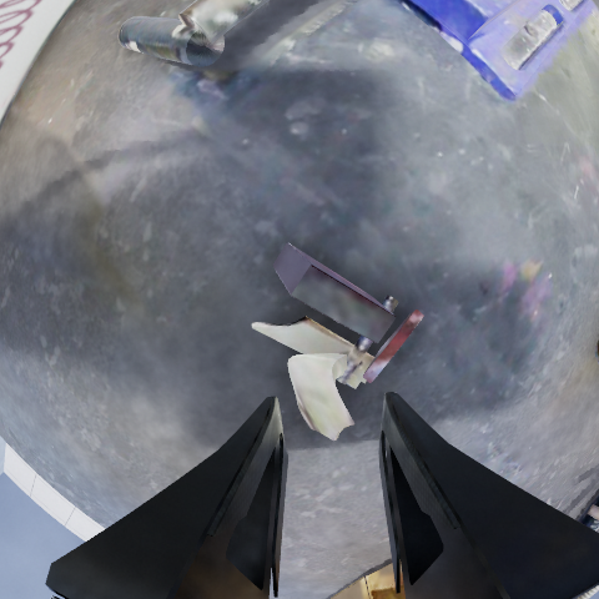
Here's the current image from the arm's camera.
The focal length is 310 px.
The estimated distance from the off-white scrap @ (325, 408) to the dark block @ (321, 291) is 42 millimeters.
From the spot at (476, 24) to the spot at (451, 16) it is 11 millimeters.
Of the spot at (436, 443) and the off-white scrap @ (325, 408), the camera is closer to the spot at (436, 443).
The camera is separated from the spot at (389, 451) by 84 millimeters.
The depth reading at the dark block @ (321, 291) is 78 millimeters.
